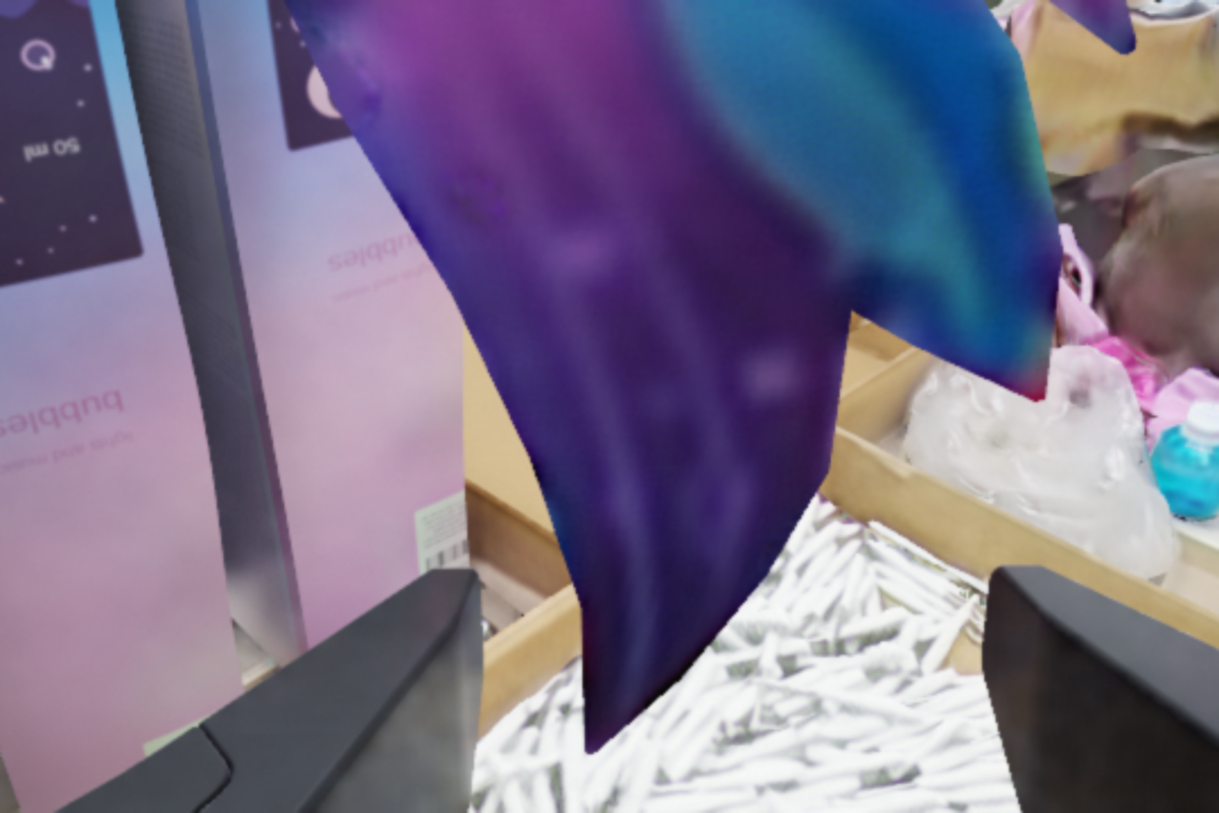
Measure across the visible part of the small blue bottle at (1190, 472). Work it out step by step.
True size ≈ 5.1 cm
Edge pixels: (1178, 515), (1202, 436)
Size in the image = √((1202 − 1178)² + (515 − 436)²) = 83 px
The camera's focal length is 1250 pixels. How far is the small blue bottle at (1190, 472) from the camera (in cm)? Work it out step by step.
Distance = focal length × true size / size in the image = 1250 × 5.1 / 83 = 76.8 cm
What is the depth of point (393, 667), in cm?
8.3
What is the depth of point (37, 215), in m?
0.39
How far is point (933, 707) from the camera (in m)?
0.61
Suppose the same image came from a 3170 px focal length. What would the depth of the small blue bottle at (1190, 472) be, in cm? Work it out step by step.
Distance = focal length × true size / size in the image = 3170 × 5.1 / 83 = 194.8 cm
